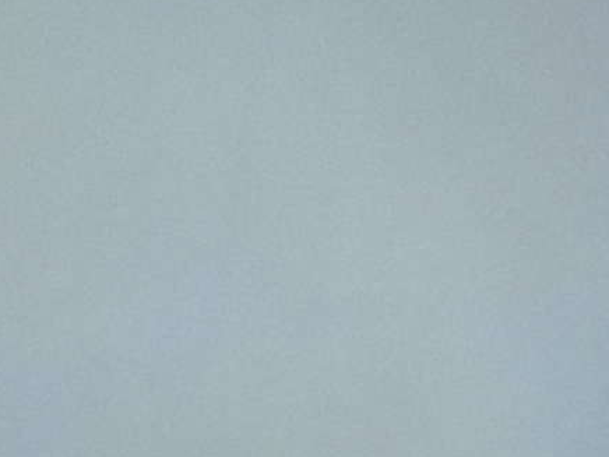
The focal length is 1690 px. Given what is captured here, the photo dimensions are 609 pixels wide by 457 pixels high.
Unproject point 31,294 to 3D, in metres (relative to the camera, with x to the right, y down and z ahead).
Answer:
(-0.059, 0.014, 0.366)

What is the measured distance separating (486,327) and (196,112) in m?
0.092

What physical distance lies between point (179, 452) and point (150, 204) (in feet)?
0.199

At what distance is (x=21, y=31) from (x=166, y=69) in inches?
1.51

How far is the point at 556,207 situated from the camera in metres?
0.467

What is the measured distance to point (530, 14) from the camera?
49.6cm

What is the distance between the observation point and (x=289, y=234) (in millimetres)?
412

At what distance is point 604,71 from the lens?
502mm

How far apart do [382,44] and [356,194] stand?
0.050 m

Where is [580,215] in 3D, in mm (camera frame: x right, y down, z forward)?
(75, -3, 470)

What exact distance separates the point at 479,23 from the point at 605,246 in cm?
7.2

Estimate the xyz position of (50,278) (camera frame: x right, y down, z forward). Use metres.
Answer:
(-0.056, 0.011, 0.370)

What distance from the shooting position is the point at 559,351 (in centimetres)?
44.4

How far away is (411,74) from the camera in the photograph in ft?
1.506

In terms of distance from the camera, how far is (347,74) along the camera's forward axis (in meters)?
0.446

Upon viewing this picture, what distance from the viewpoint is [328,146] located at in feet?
1.417

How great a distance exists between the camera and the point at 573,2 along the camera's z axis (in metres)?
0.509
